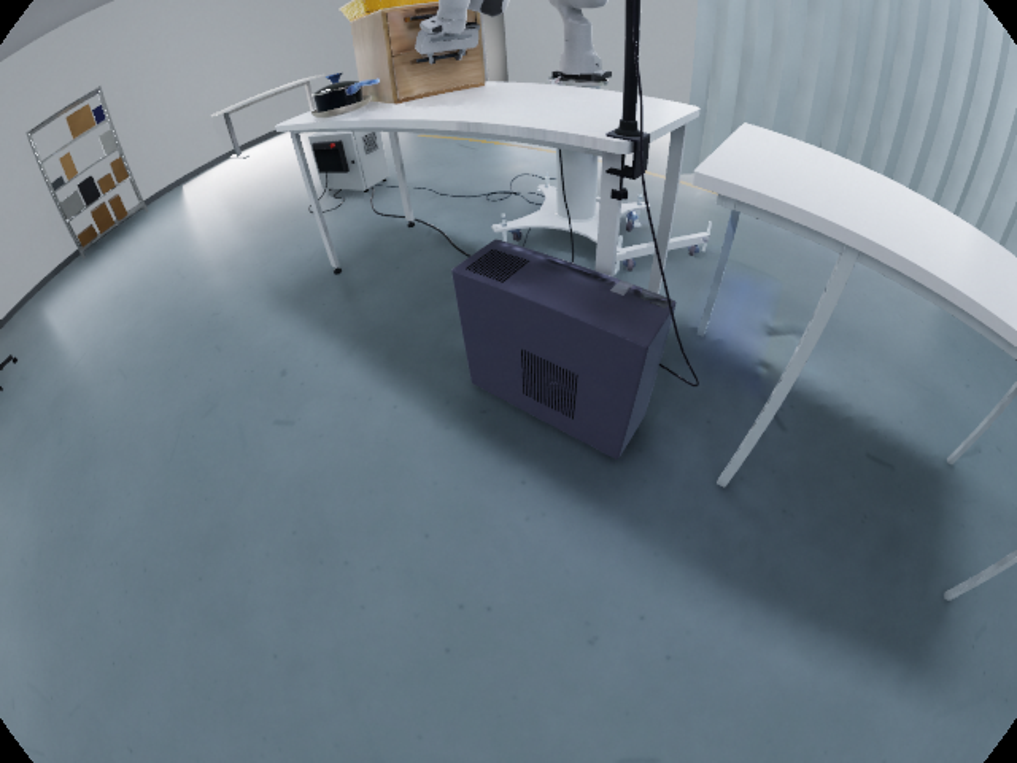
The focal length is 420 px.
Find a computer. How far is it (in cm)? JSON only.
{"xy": [614, 348], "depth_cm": 82.0}
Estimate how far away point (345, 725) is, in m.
0.649
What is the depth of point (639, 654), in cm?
74.3
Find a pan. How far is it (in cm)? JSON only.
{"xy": [347, 99], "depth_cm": 107.1}
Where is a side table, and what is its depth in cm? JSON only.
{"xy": [817, 197], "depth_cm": 51.4}
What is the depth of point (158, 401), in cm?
133.3
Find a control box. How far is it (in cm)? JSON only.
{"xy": [364, 166], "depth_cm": 235.5}
